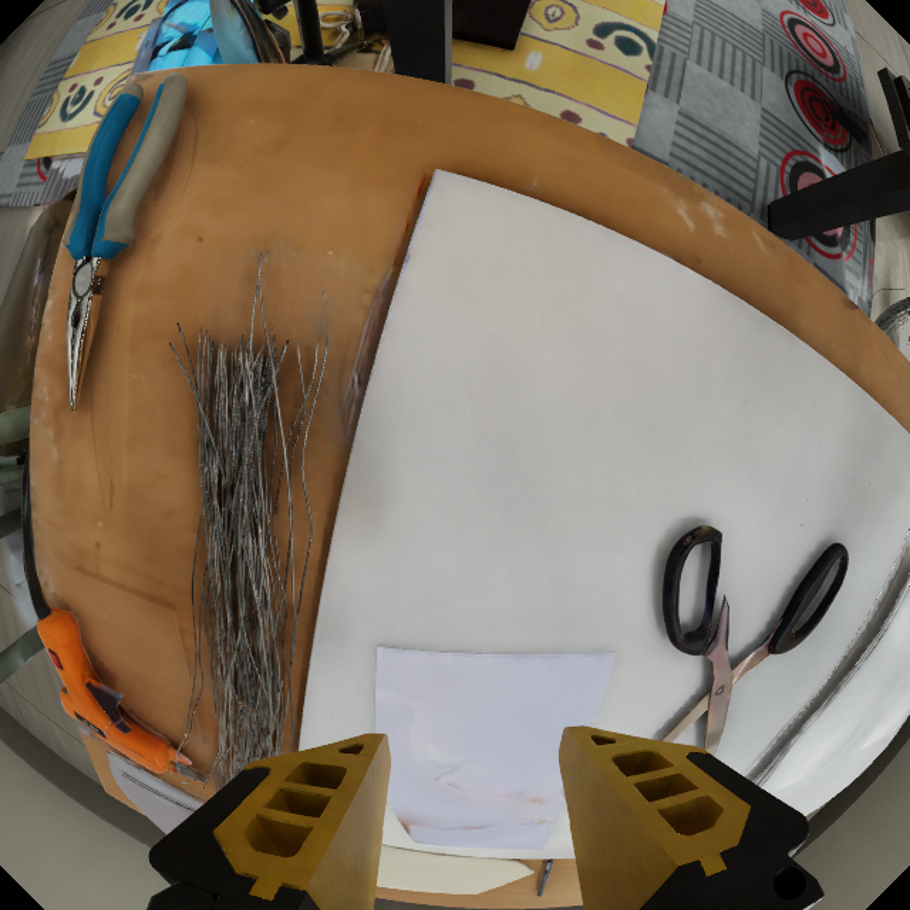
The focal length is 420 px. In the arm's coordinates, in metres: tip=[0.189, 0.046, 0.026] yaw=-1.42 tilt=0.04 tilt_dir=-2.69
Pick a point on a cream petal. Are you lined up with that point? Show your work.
Cream petal: at (437, 869)
Going straight down, the gripper lands at: (467, 608)
Error right in the image: about -0.020 m
Error up in the image: about -0.281 m
Image right, in the arm's axes = (cos(yaw), sin(yaw)) = (cos(-1.42), sin(-1.42)) = (0.150, -0.989)
Image up, in the arm's axes = (-sin(yaw), cos(yaw)) = (0.989, 0.150)
Move = error right * image right + error up * image up = -0.020 * (0.150, -0.989) + (-0.281) * (0.989, 0.150) = (-0.281, -0.022) m
New position = tip + move = (0.189, 0.046) + (-0.281, -0.022) = (-0.092, 0.024) m
Length of the move = sqrt((-0.281)^2 + (-0.022)^2) = 0.282 m
Lined up (within 0.02 m)? 0.282 >= 0.02, so no
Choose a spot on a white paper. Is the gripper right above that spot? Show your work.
White paper: at (496, 718)
Going straight down, the gripper lands at: (467, 608)
Error right in the image: about 0.015 m
Error up in the image: about -0.067 m
Image right, in the arm's axes = (cos(yaw), sin(yaw)) = (cos(-1.42), sin(-1.42)) = (0.150, -0.989)
Image up, in the arm's axes = (-sin(yaw), cos(yaw)) = (0.989, 0.150)
Move = error right * image right + error up * image up = 0.015 * (0.150, -0.989) + (-0.067) * (0.989, 0.150) = (-0.064, -0.025) m
New position = tip + move = (0.189, 0.046) + (-0.064, -0.025) = (0.125, 0.021) m
Length of the move = sqrt((-0.064)^2 + (-0.025)^2) = 0.069 m
Lined up (within 0.02 m)? 0.069 >= 0.02, so no
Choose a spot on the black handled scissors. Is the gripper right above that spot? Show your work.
Black handled scissors: at (704, 533)
Going straight down, the gripper lands at: (467, 608)
Error right in the image: about 0.098 m
Error up in the image: about 0.032 m
Image right, in the arm's axes = (cos(yaw), sin(yaw)) = (cos(-1.42), sin(-1.42)) = (0.150, -0.989)
Image up, in the arm's axes = (-sin(yaw), cos(yaw)) = (0.989, 0.150)
Move = error right * image right + error up * image up = 0.098 * (0.150, -0.989) + 0.032 * (0.989, 0.150) = (0.046, -0.092) m
New position = tip + move = (0.189, 0.046) + (0.046, -0.092) = (0.235, -0.046) m
Length of the move = sqrt(0.046^2 + (-0.092)^2) = 0.103 m
Lined up (within 0.02 m)? 0.103 >= 0.02, so no
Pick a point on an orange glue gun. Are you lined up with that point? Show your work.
Orange glue gun: at (115, 730)
Going straight down, the gripper lands at: (467, 608)
Error right in the image: about -0.233 m
Error up in the image: about -0.119 m
Image right, in the arm's axes = (cos(yaw), sin(yaw)) = (cos(-1.42), sin(-1.42)) = (0.150, -0.989)
Image up, in the arm's axes = (-sin(yaw), cos(yaw)) = (0.989, 0.150)
Move = error right * image right + error up * image up = -0.233 * (0.150, -0.989) + (-0.119) * (0.989, 0.150) = (-0.153, 0.213) m
New position = tip + move = (0.189, 0.046) + (-0.153, 0.213) = (0.036, 0.259) m
Length of the move = sqrt((-0.153)^2 + 0.213^2) = 0.262 m
Lined up (within 0.02 m)? 0.262 >= 0.02, so no
